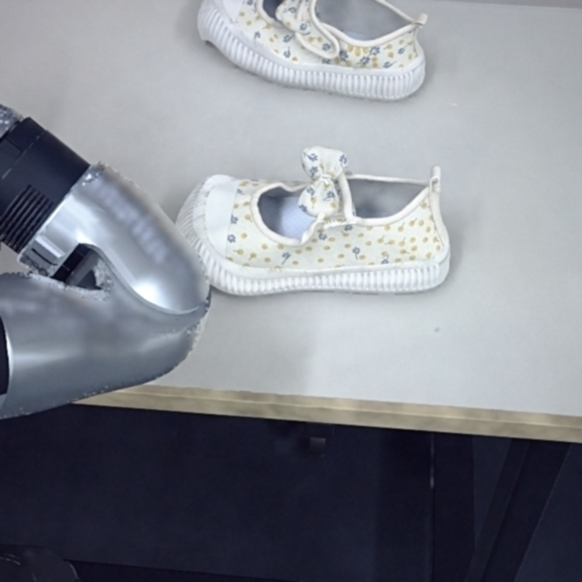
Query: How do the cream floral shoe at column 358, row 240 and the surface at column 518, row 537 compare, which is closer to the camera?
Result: the cream floral shoe at column 358, row 240
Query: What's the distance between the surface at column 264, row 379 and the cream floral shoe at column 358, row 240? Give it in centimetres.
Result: 11 cm
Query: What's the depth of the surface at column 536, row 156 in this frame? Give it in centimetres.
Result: 86 cm
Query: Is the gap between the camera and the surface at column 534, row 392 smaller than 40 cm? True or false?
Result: false
